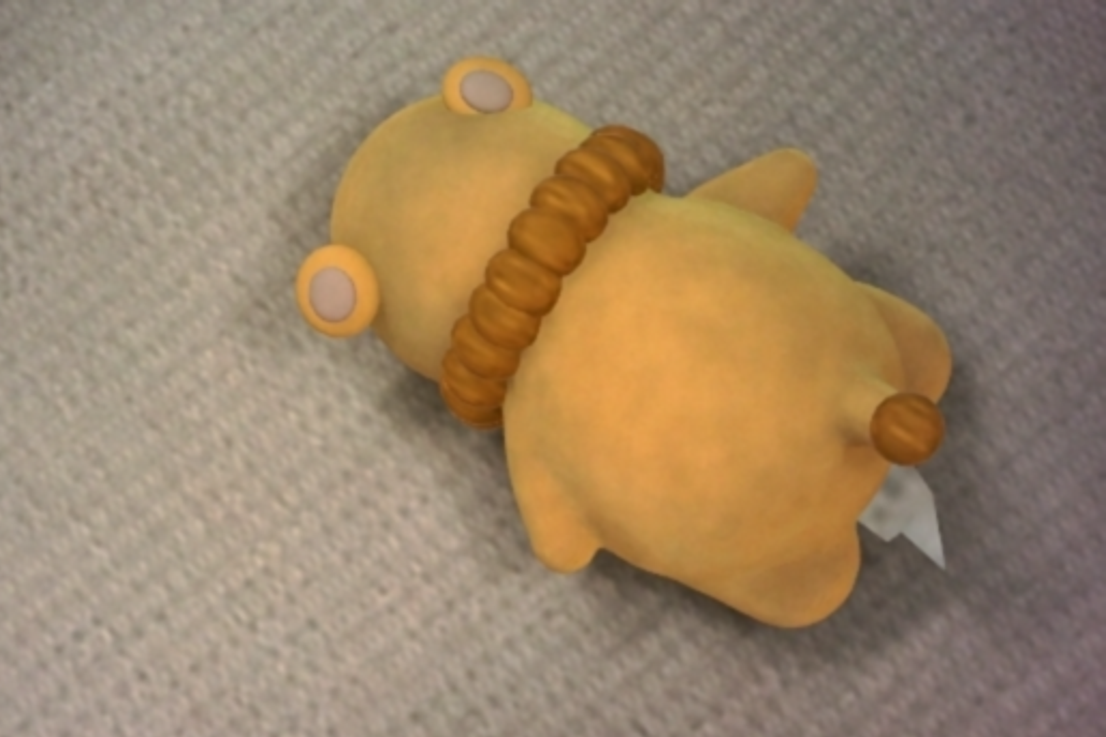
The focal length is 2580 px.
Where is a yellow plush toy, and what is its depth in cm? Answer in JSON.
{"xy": [662, 426], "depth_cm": 75.8}
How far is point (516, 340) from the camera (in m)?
0.782
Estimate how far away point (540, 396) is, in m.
0.782
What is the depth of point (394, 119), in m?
0.823
